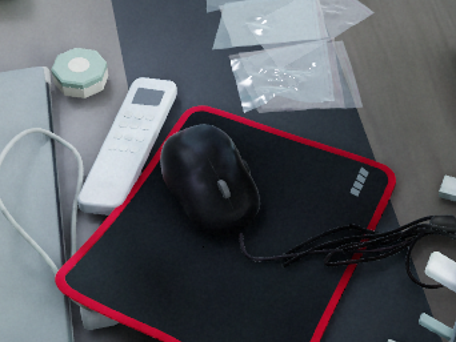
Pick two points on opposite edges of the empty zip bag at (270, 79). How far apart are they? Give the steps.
Real size: about 8.8 cm
Edge pixels: (237, 85), (330, 69)
Apparent size = sqrt((330 - 237)^2 + (85 - 69)^2) = 94 px
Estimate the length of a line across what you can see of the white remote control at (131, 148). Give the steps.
Real size: about 4.0 cm
Edge pixels: (106, 136), (147, 156)
Apparent size = sqrt((147 - 106)^2 + (156 - 136)^2) = 46 px
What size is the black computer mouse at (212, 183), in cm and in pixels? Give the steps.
Real size: about 10.2 cm
Edge pixels: (179, 131), (241, 228)
Apparent size = sqrt((241 - 179)^2 + (228 - 131)^2) = 115 px
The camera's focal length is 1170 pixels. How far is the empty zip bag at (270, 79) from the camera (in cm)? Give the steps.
Depth = focal length * real size / apparent size = 1170 * 8.8 / 94 = 109.5 cm
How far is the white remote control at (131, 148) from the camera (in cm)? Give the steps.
Depth = focal length * real size / apparent size = 1170 * 4.0 / 46 = 101.7 cm
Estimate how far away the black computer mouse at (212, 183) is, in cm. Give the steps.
Depth = focal length * real size / apparent size = 1170 * 10.2 / 115 = 103.8 cm
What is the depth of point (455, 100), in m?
1.093
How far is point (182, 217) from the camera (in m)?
0.973
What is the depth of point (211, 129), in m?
0.998
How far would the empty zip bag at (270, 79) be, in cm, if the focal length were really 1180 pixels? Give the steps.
Depth = focal length * real size / apparent size = 1180 * 8.8 / 94 = 110.5 cm
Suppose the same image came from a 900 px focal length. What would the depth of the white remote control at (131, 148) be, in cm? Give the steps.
Depth = focal length * real size / apparent size = 900 * 4.0 / 46 = 78.3 cm
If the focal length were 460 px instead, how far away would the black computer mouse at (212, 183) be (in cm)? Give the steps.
Depth = focal length * real size / apparent size = 460 * 10.2 / 115 = 40.8 cm
